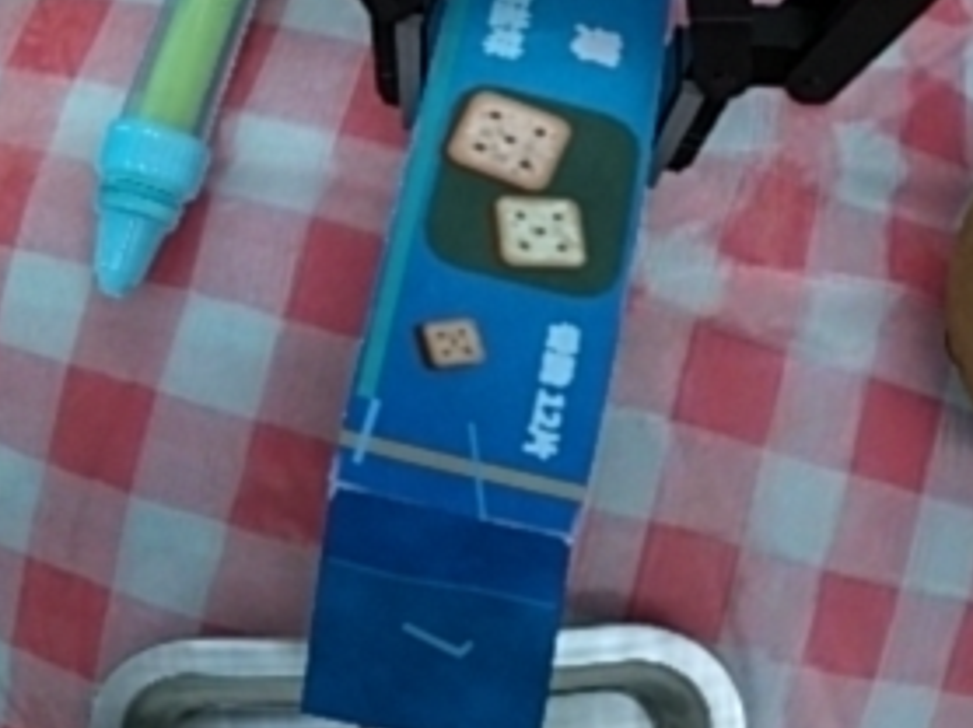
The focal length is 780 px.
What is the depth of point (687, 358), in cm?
21.6
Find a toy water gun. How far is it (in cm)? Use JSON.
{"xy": [190, 54], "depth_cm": 19.8}
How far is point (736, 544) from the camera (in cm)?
21.1
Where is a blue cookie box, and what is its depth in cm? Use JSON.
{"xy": [523, 229], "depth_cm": 16.1}
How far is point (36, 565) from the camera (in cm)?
21.2
